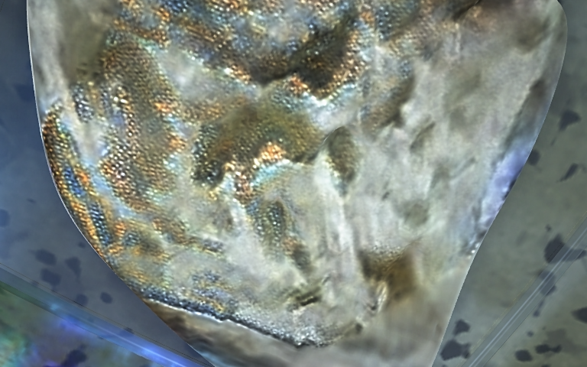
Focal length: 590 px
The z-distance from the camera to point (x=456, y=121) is 100 mm.
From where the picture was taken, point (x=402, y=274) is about 111 mm away.
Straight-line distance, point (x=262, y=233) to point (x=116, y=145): 30 mm.
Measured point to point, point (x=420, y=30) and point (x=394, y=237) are 36 mm apart.
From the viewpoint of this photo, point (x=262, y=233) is 106 mm away.
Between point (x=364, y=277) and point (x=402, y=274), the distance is 7 mm.
